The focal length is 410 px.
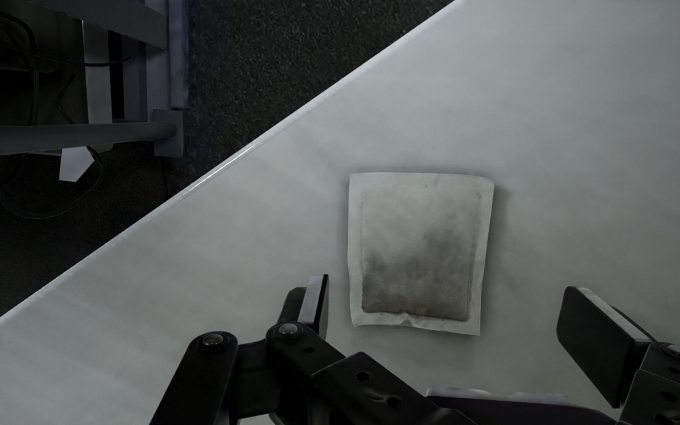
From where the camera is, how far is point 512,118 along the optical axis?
0.587ft

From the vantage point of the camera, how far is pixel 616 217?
0.614 feet

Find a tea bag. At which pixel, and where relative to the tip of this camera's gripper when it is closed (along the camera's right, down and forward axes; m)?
(401, 282), offset (-0.009, 0.003, 0.029)

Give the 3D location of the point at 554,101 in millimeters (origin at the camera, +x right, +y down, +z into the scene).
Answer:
(93, -48, 176)

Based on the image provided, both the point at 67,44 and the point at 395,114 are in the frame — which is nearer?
the point at 395,114

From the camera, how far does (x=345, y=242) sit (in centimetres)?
19.9

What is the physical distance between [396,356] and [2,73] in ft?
3.577

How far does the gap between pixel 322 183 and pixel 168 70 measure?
3.174 ft

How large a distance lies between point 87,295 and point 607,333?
0.766 feet

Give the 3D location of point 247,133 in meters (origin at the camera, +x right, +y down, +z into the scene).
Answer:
(-0.249, -0.213, 1.086)

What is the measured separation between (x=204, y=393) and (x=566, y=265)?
17.6 cm

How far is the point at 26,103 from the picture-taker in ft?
2.952

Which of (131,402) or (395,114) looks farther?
(131,402)

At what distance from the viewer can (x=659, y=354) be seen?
0.335 feet

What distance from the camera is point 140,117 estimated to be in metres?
0.991

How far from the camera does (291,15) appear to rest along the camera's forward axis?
100.6 centimetres

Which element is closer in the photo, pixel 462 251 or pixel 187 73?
pixel 462 251

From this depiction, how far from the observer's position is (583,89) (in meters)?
0.174
